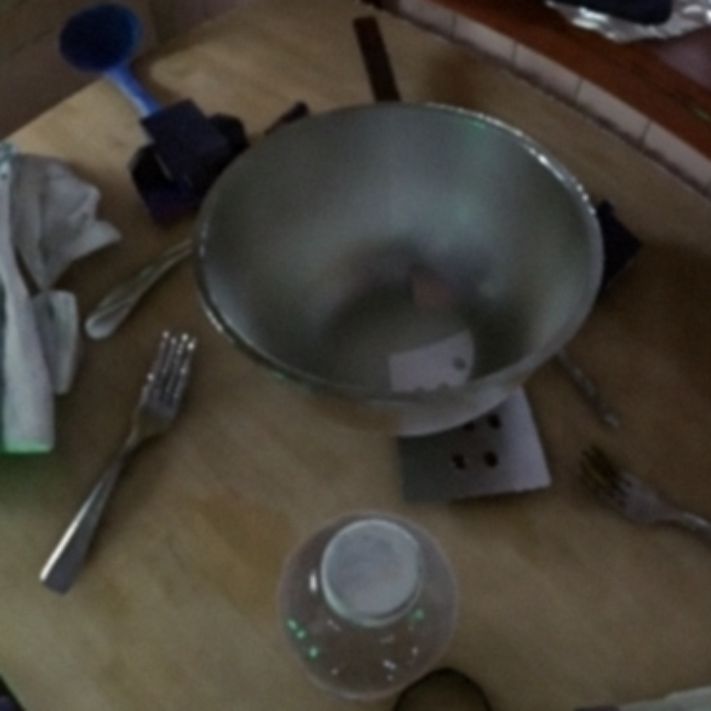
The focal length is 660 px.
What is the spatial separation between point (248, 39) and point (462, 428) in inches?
18.92

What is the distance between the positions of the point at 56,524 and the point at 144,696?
122 mm

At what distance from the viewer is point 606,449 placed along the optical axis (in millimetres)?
404

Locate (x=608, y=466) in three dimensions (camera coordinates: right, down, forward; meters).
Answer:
(0.157, 0.065, 0.386)

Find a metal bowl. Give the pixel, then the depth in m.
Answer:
(332, 184), 0.432 m

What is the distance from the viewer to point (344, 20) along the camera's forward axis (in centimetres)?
66.3

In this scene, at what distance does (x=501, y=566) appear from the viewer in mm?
364

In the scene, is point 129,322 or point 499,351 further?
point 129,322

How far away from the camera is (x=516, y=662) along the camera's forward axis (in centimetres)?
33.4

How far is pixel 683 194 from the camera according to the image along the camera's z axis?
534 mm

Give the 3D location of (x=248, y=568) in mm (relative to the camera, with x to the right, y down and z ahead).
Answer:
(-61, 121, 361)

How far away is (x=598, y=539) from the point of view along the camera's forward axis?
1.222ft

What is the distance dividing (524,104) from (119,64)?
1.306ft

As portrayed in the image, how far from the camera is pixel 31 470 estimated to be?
39.1 cm

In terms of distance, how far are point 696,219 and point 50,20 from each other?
96.6 cm

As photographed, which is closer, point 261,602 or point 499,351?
point 261,602

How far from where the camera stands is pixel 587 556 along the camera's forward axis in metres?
0.367

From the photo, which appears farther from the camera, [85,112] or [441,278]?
[85,112]
